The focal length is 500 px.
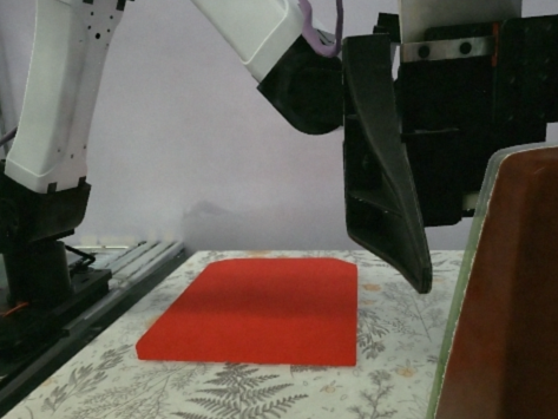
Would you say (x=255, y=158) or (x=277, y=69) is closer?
(x=277, y=69)

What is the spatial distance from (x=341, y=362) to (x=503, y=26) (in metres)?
0.29

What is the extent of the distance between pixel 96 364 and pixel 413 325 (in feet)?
0.98

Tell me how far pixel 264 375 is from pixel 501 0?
315 mm

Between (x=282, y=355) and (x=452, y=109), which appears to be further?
(x=282, y=355)

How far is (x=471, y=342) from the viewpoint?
0.547 feet

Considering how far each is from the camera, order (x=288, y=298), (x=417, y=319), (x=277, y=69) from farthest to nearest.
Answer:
(x=288, y=298) > (x=417, y=319) > (x=277, y=69)

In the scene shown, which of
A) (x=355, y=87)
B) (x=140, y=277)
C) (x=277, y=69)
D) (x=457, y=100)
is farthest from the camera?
(x=140, y=277)

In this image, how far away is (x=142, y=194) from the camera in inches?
33.28

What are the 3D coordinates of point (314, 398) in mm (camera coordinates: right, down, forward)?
(27, 142, 375)

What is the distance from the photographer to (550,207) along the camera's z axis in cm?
13.6

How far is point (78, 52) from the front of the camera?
0.44 metres

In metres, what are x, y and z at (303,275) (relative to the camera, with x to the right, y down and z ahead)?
(0.032, 0.085, 0.638)

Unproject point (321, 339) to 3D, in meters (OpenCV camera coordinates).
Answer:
(0.039, 0.121, 0.464)

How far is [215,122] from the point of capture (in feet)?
2.61

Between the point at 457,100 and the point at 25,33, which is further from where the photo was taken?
the point at 25,33

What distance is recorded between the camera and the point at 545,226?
0.14 meters

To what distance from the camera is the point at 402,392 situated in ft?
1.24

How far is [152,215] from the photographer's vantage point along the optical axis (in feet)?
2.79

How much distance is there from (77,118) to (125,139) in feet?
1.20

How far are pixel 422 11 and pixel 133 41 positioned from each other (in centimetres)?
64.2

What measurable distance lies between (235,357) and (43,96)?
0.969 feet

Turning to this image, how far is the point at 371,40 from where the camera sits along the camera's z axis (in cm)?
22.7
